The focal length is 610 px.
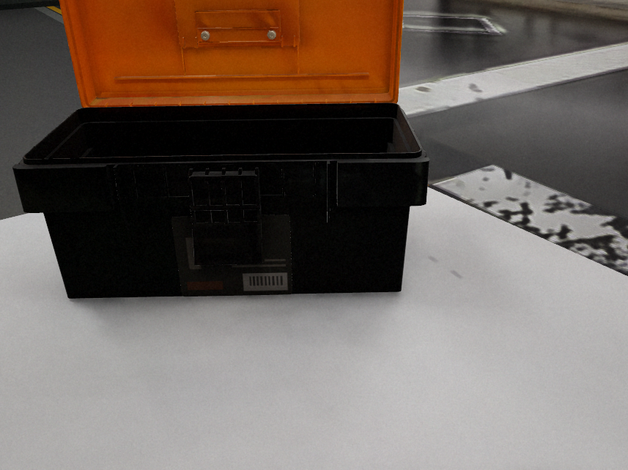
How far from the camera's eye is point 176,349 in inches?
21.05

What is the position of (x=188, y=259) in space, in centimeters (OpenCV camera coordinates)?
(-12.0, 2.3, 58.3)

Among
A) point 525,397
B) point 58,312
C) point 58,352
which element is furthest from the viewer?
point 58,312

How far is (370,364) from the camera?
51.4 cm

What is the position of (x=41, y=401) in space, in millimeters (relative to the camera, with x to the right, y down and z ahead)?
(-214, 131, 480)

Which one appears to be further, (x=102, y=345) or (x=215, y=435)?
(x=102, y=345)

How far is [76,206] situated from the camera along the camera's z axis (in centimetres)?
54.1

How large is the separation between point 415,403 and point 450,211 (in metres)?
0.353

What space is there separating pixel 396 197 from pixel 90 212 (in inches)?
10.94

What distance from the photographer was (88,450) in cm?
43.5

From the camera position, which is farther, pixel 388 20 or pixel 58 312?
pixel 388 20

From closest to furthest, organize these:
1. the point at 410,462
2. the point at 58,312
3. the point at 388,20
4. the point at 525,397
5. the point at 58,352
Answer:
the point at 410,462 → the point at 525,397 → the point at 58,352 → the point at 58,312 → the point at 388,20

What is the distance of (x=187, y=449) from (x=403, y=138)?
35.7 centimetres

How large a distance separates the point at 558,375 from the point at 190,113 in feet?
1.494

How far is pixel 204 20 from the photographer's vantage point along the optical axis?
67.4 cm

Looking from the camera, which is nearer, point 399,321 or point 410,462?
point 410,462

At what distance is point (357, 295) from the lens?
0.607 metres

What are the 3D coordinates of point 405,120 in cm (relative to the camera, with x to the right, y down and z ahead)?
(9.3, -11.6, 61.8)

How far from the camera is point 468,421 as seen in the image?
45.5cm

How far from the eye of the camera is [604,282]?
62.1 centimetres

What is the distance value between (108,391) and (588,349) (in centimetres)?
40.5

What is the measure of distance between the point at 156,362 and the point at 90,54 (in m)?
0.378

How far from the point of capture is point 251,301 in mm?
599
